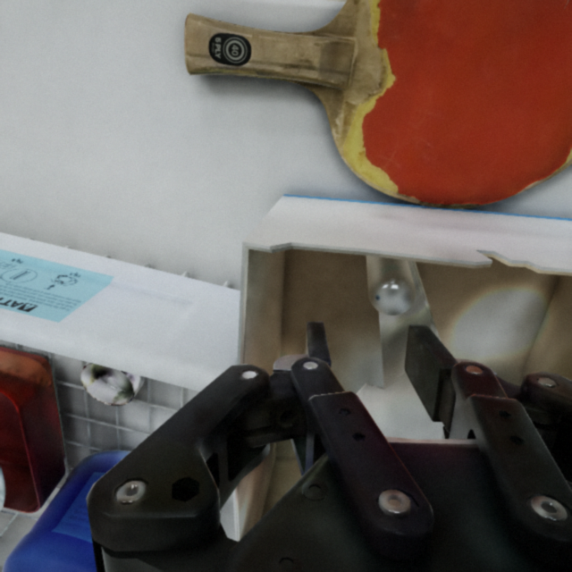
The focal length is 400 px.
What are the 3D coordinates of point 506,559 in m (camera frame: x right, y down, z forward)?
(0.036, 0.044, 0.065)

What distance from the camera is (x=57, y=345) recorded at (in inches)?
8.65

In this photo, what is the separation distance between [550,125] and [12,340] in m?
0.336

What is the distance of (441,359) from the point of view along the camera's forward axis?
13.4cm

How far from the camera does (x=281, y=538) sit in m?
0.069

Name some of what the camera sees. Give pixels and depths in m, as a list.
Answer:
- white dish rack (37, 307): 0.237 m

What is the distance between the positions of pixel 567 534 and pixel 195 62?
27.2 centimetres

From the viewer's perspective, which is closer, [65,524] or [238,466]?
[238,466]

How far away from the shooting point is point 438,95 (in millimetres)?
242

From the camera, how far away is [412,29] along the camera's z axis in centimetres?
22.8

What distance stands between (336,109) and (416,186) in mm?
73

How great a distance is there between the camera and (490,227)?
23.3 cm

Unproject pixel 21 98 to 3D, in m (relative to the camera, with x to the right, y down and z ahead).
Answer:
(-0.195, -0.138, 0.296)

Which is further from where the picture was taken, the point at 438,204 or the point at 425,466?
the point at 438,204

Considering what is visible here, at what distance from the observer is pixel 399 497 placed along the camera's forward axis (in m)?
0.068

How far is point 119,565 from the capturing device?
0.072 m

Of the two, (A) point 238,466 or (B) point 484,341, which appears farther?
(B) point 484,341

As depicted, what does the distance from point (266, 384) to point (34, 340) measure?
17.0cm
